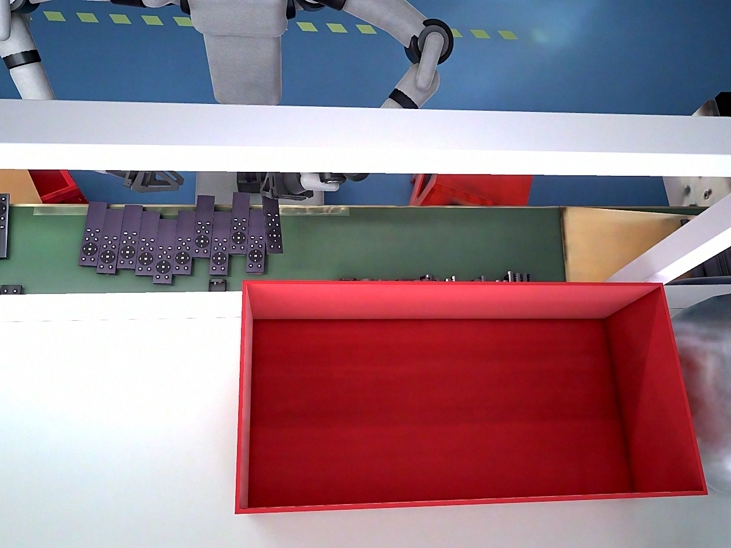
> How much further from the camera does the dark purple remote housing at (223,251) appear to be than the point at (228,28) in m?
0.223
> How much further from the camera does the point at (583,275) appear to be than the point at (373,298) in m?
0.731
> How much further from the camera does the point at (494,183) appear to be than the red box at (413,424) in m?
1.155
